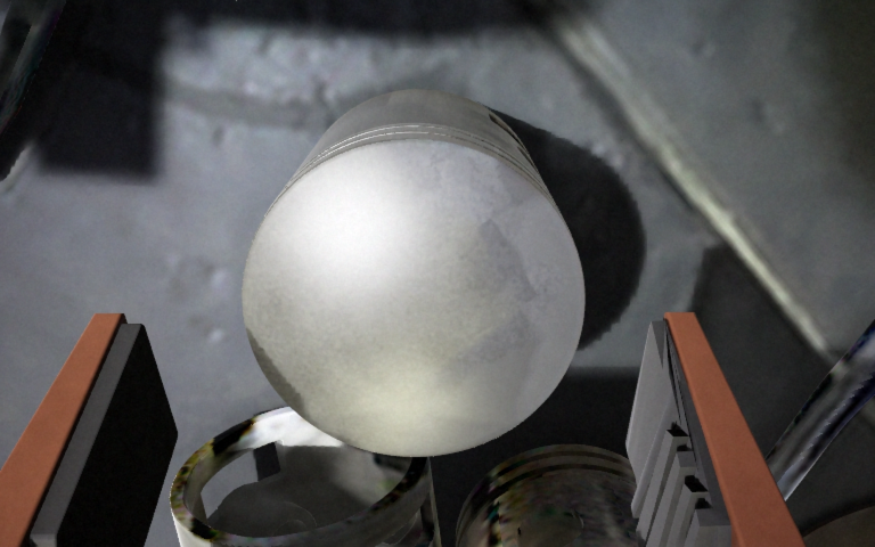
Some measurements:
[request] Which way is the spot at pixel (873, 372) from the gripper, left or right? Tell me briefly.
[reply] I'd say right.
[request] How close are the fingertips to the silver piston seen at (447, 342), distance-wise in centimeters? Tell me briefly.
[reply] approx 1.1 centimetres
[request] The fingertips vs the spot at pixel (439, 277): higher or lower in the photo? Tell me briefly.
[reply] The fingertips are lower in the photo.
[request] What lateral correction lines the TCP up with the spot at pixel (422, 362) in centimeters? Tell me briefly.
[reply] Should be 0.4 centimetres to the right.
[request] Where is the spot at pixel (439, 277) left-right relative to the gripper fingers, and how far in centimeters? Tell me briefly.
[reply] My estimate is 0.6 centimetres to the right.
